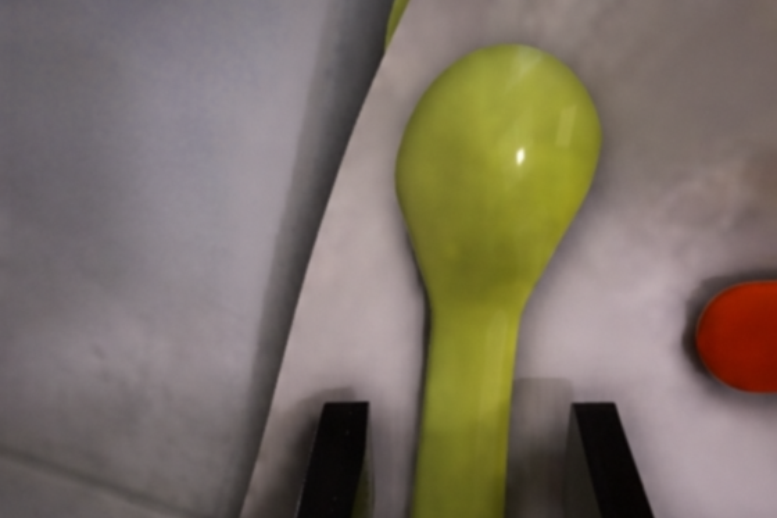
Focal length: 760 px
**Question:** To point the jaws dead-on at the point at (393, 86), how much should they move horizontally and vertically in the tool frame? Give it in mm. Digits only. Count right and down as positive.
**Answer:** [-11, -55]

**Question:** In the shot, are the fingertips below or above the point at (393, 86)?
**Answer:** below

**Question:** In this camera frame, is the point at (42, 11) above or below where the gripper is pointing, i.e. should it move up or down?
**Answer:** up

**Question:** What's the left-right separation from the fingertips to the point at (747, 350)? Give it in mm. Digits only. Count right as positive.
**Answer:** 45

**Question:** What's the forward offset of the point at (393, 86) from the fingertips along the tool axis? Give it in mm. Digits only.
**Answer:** 11

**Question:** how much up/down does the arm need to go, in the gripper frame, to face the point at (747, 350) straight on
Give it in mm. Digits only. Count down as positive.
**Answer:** -15

